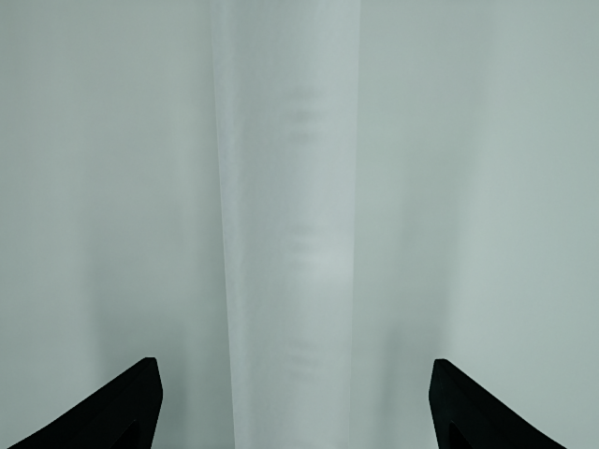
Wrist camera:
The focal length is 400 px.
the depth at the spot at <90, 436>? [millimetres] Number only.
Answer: 74
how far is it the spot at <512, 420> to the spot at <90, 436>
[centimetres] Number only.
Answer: 7.7
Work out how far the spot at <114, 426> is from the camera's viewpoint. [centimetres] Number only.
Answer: 8.2
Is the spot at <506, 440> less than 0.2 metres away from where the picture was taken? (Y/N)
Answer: Y
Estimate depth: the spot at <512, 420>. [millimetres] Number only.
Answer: 73
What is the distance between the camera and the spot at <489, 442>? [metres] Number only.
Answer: 0.074
